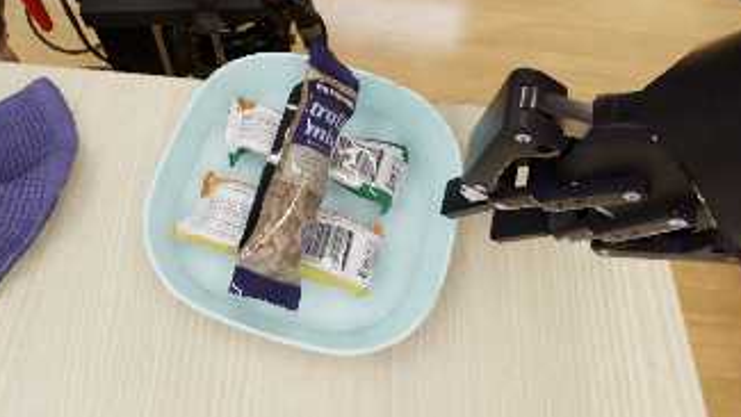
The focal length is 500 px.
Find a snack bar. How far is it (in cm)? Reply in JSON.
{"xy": [265, 260], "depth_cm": 26.8}
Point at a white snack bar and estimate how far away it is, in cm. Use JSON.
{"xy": [354, 160], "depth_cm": 32.1}
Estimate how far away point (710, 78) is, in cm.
15.0
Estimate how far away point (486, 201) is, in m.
0.243
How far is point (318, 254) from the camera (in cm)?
29.2
